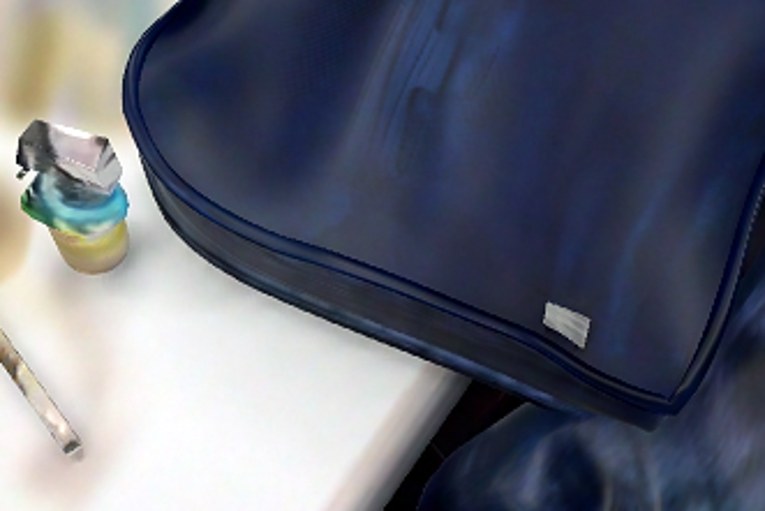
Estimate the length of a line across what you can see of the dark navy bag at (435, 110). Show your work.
Physical size ≈ 37.9 cm
Edge pixels: (167, 11), (753, 229)
Apparent size = sqrt((753 - 167)^2 + (229 - 11)^2) = 625 px
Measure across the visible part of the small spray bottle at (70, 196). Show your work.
Physical size ≈ 6.3 cm
Edge pixels: (21, 196), (127, 196)
Apparent size = 127 - 21 = 106 px
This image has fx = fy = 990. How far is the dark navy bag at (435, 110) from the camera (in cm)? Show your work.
Distance = focal length * physical size / apparent size = 990 * 37.9 / 625 = 60.0 cm
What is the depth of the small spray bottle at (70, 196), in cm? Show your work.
Distance = focal length * physical size / apparent size = 990 * 6.3 / 106 = 58.8 cm
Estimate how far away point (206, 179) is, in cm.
58.5
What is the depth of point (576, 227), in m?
0.579
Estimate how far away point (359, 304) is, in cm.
60.3
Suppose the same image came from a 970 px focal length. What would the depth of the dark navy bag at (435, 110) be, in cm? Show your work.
Distance = focal length * physical size / apparent size = 970 * 37.9 / 625 = 58.8 cm
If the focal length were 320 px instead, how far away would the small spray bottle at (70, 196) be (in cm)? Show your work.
Distance = focal length * physical size / apparent size = 320 * 6.3 / 106 = 19.0 cm
